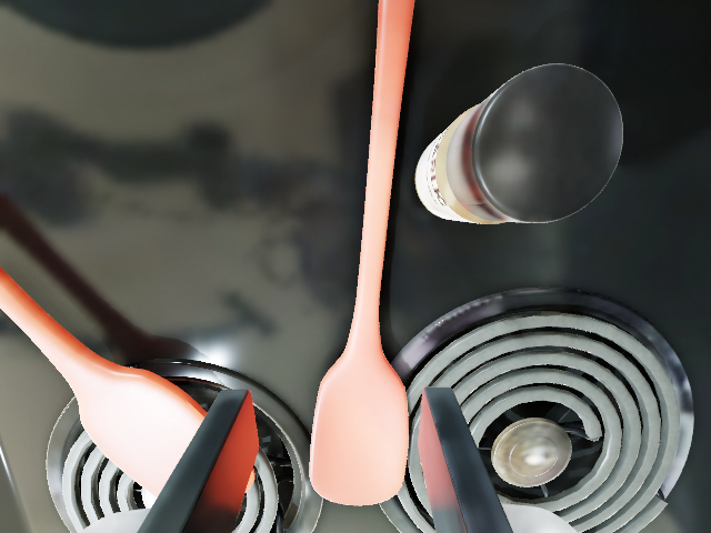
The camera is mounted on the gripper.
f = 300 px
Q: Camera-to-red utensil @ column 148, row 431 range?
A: about 6.7 inches
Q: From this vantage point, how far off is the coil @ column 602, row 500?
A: about 7.5 inches
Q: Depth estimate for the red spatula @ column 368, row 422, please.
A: about 6.9 inches
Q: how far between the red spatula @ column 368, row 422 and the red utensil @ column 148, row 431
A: about 5.0 inches
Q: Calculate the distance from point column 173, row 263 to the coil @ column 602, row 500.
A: about 12.0 inches
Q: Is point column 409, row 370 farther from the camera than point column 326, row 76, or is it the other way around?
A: point column 409, row 370
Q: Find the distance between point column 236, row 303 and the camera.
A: about 7.0 inches
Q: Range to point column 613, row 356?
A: about 6.7 inches
